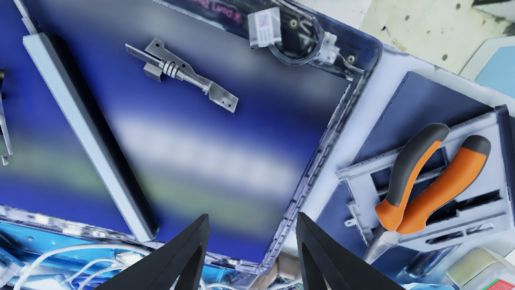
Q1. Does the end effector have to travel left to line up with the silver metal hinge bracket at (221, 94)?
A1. yes

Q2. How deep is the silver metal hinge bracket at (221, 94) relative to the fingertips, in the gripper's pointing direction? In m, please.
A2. That'd be 0.064 m.

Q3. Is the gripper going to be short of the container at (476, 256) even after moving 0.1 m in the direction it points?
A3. no

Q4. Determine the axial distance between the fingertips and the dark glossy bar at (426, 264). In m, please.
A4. 0.071 m forward.

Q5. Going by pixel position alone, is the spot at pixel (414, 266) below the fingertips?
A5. Yes.

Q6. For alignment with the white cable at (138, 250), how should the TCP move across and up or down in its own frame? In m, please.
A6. You'd move 0.122 m left and 0.098 m down.

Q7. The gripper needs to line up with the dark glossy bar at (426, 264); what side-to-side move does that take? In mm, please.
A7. About 193 mm right, I think.

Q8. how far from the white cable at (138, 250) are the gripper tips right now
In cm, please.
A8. 16.8 cm from the fingertips.

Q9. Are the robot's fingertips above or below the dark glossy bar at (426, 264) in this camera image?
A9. In the camera image, the robot's fingertips are above the dark glossy bar at (426, 264).

